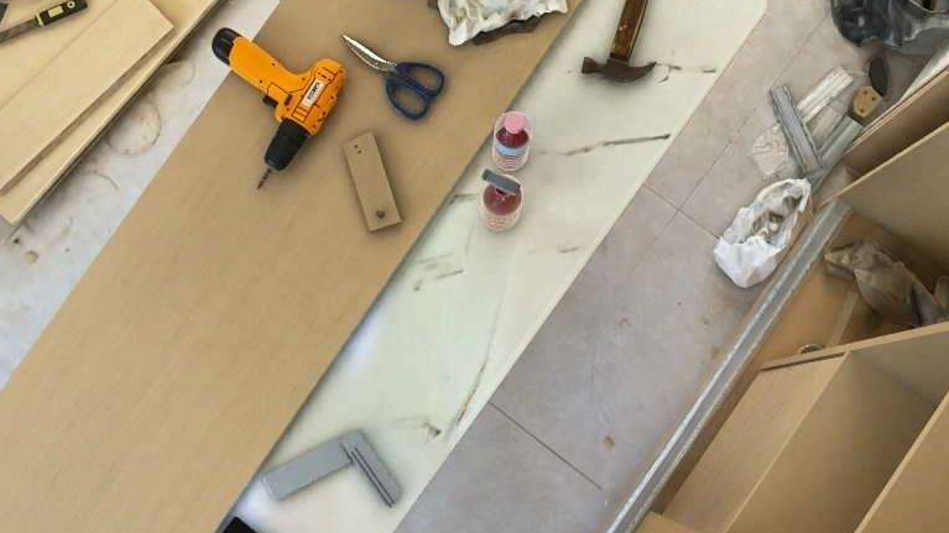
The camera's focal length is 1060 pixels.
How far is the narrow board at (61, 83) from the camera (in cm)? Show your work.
Actual size ~ 13.8 cm
Endpoints: (47, 68), (87, 111)
Size in pixels = sqrt((87 - 47)**2 + (111 - 68)**2) = 59 px
Distance = focal length * actual size / size in pixels = 1060 * 13.8 / 59 = 247.9 cm
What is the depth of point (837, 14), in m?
2.40
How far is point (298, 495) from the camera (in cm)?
159.0
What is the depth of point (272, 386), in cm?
159.3
